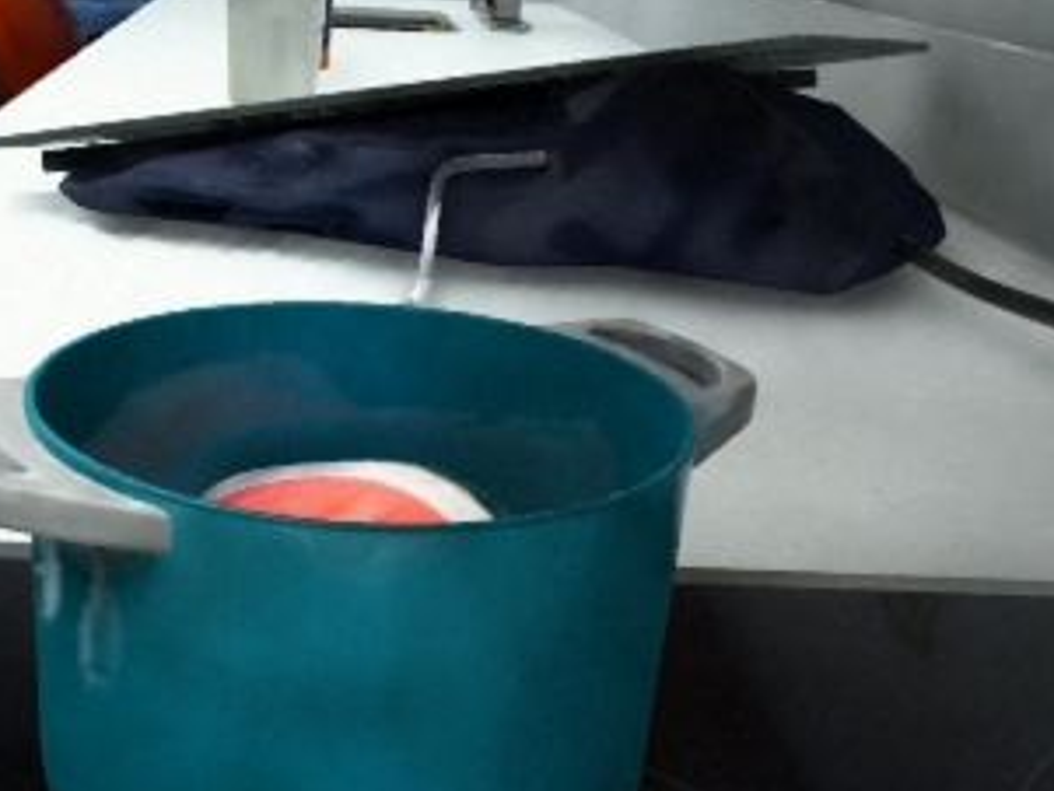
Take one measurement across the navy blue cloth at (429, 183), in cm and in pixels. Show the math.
Physical span ≈ 42.1 cm
Edge pixels: (59, 190), (913, 175)
Span in pixels = √((913 − 59)² + (190 − 175)²) = 854 px
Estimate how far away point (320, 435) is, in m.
0.317
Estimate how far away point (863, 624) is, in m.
0.362
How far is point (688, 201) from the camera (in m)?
0.650
